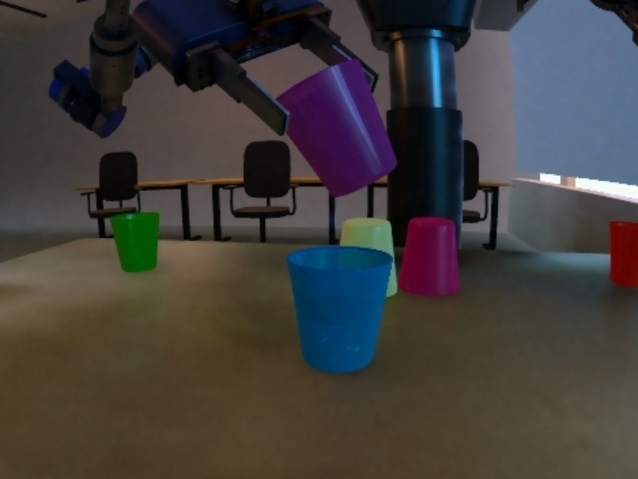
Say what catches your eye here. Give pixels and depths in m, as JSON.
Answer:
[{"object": "purple plastic cup", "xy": [351, 159], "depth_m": 0.276}, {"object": "pink plastic cup", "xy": [434, 251], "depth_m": 0.466}, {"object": "green plastic cup", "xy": [138, 226], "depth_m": 0.549}, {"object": "red plastic cup", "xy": [626, 241], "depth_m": 0.458}, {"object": "blue plastic cup", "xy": [339, 276], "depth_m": 0.267}]

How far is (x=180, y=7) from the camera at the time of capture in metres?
0.289

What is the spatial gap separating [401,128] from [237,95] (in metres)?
0.523

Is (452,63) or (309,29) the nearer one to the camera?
(309,29)

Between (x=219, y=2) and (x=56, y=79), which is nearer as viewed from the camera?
(x=219, y=2)

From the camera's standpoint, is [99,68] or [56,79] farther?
[56,79]

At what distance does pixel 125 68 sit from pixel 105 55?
0.147 feet

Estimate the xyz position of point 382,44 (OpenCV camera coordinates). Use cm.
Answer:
(13.6, -39.2, 75.6)

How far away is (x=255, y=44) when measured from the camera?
31.9 centimetres

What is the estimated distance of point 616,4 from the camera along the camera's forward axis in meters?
0.610

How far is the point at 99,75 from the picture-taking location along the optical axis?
491 mm

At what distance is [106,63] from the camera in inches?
18.40

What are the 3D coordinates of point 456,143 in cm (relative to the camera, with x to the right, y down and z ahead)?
(26.6, -18.3, 74.4)

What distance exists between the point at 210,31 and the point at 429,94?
544 mm

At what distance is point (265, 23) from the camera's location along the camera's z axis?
300 millimetres

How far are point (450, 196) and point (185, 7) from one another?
0.599m

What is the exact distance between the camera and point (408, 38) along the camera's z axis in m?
0.713

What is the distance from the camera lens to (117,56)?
462mm
